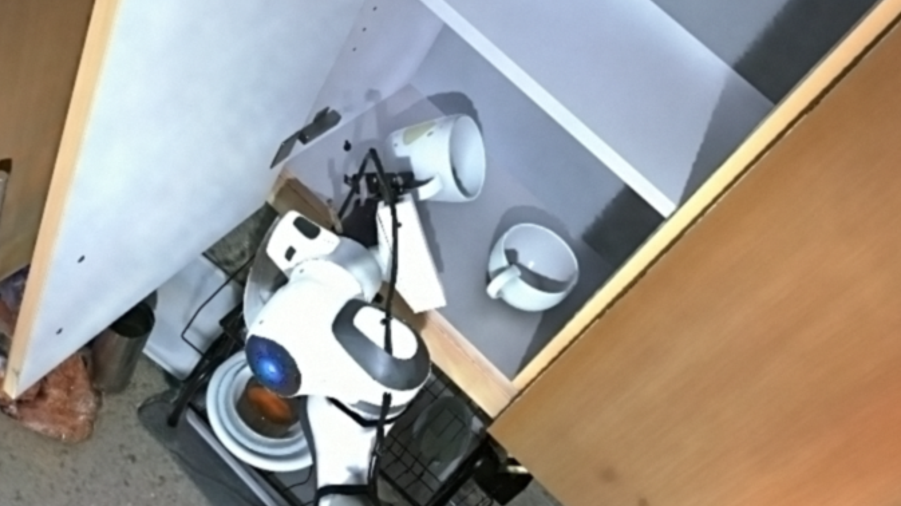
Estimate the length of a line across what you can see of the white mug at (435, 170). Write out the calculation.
Actual size ≈ 9.8 cm
Endpoints: (427, 122), (440, 200)
Size in the image = √((440 − 427)² + (200 − 122)²) = 79 px
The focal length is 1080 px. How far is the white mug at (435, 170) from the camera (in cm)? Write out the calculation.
Distance = focal length × actual size / size in the image = 1080 × 9.8 / 79 = 134.0 cm
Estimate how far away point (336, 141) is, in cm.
140.2
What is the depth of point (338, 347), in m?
1.066
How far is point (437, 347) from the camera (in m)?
1.321
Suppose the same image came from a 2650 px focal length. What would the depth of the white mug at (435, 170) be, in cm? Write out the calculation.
Distance = focal length × actual size / size in the image = 2650 × 9.8 / 79 = 328.7 cm
